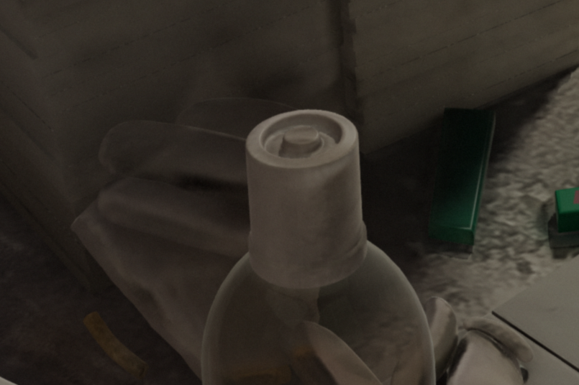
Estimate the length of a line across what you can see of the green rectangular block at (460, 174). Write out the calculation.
Actual span ≈ 2.5 cm
Edges: (435, 171), (485, 178)
Span in the image = √((485 − 435)² + (178 − 171)²) = 50 px
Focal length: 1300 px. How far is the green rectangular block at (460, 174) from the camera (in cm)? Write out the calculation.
Distance from the camera = focal length × actual span / span in the image = 1300 × 2.5 / 50 = 65.0 cm
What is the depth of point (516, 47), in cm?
71.5
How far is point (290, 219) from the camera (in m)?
0.321
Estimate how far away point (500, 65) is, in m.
0.715
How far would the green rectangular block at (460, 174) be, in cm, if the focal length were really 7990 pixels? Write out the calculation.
Distance from the camera = focal length × actual span / span in the image = 7990 × 2.5 / 50 = 399.5 cm
